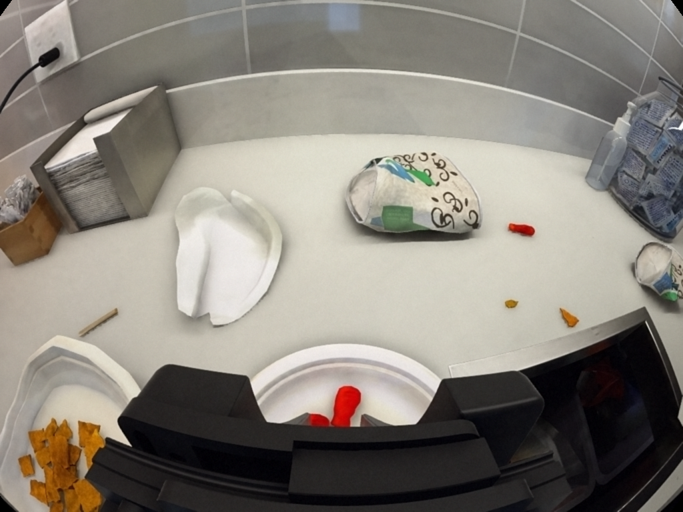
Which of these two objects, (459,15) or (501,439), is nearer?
(501,439)

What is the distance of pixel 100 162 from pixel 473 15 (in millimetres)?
511

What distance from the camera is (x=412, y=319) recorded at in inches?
8.09

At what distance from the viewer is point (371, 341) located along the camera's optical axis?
193mm

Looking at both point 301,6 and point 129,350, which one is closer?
point 129,350

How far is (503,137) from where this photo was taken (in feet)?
1.374

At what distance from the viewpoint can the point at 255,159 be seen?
352 mm

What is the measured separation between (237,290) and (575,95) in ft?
2.106

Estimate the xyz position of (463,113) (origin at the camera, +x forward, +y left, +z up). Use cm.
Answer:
(38.5, -19.1, 22.4)

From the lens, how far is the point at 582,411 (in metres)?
0.346

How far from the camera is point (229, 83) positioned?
32.2 centimetres

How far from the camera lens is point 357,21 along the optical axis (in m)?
0.292

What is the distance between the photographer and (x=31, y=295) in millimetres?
194

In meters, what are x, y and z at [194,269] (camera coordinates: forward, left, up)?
(0.210, 0.118, -0.011)

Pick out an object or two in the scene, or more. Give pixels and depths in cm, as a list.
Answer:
- white crumpled plate [223,277]: 22.4 cm
- jelly sweet [347,407]: 15.5 cm
- clear pump bottle [603,157]: 31.8 cm
- napkin dispenser [149,127]: 27.4 cm
- crumpled paper cup [652,267]: 20.8 cm

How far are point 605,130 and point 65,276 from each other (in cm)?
94.0

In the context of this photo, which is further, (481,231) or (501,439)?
(481,231)

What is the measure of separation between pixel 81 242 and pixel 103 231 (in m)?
0.036
